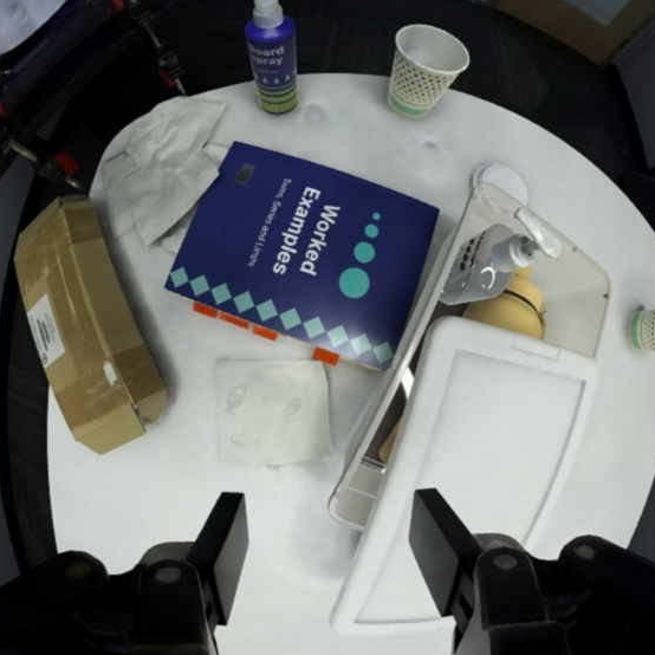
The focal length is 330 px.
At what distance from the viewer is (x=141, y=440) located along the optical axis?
0.347 meters

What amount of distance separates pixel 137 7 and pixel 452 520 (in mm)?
446

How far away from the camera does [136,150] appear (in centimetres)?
34.4

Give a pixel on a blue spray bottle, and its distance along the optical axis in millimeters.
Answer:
[278,71], 278 millimeters

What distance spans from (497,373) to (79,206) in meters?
0.471

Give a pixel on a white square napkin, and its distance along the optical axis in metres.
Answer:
(254,425), 0.355 metres

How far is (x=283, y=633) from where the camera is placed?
0.352m

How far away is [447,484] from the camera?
0.800 ft

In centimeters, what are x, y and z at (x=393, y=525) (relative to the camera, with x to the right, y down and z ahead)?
(5.5, 16.2, 23.6)

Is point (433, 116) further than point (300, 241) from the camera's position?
Yes

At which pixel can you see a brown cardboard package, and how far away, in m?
(108, 332), 0.290 m

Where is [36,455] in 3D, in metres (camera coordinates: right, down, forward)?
(-1.295, 0.591, 0.997)

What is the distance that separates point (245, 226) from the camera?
31.5cm

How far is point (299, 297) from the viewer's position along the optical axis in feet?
1.042

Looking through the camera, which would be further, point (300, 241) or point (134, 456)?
point (134, 456)

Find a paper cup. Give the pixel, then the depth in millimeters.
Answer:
(427, 65), 324 millimeters

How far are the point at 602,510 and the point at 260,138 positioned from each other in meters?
0.810

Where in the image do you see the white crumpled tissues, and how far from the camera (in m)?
[166,160], 0.339 m

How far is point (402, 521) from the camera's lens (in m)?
0.241

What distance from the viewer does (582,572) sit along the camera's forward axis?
0.126 feet

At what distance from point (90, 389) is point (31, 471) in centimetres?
144.5

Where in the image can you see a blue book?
(265, 235)

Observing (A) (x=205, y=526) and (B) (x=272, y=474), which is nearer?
(A) (x=205, y=526)
